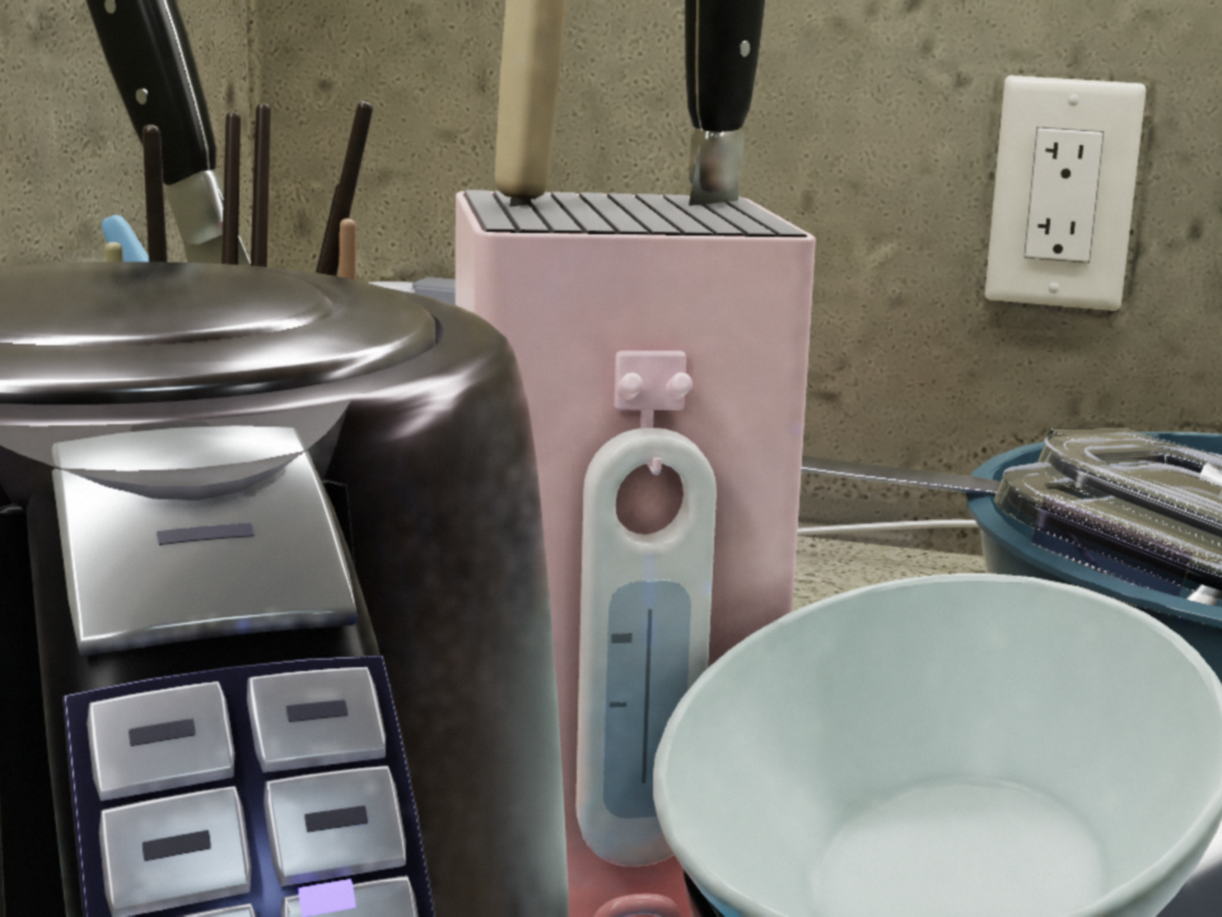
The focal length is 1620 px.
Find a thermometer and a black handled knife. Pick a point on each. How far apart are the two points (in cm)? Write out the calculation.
Thermometer: at (643, 670), depth ≈ 46.9 cm
Black handled knife: at (736, 52), depth ≈ 49.7 cm
Offset in the image plane ≈ 18.8 cm
Depth offset = 49.7 - 46.9 = 2.8 cm
Total distance = sqrt(offset in the image plane^2 + depth offset^2) = sqrt(18.8^2 + 2.8^2) = 19.0 cm
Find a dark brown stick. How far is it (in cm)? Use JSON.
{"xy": [346, 204], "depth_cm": 42.6}
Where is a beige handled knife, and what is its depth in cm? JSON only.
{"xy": [522, 32], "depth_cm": 47.3}
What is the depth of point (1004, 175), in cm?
84.4
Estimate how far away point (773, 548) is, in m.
0.484
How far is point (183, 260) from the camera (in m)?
0.864
